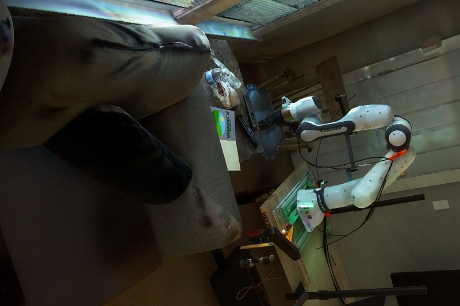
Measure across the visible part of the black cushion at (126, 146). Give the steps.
Actual size ≈ 23.8 cm
Edge pixels: (102, 184), (141, 125)
Size in the image = √((141 − 102)² + (184 − 125)²) = 71 px
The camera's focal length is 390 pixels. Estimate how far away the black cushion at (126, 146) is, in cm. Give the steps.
Distance = focal length × actual size ÷ size in the image = 390 × 23.8 ÷ 71 = 130.7 cm
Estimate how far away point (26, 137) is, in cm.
105.4
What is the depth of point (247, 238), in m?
2.924
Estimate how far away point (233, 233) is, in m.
1.595
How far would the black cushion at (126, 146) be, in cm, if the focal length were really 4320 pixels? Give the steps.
Distance = focal length × actual size ÷ size in the image = 4320 × 23.8 ÷ 71 = 1448.1 cm
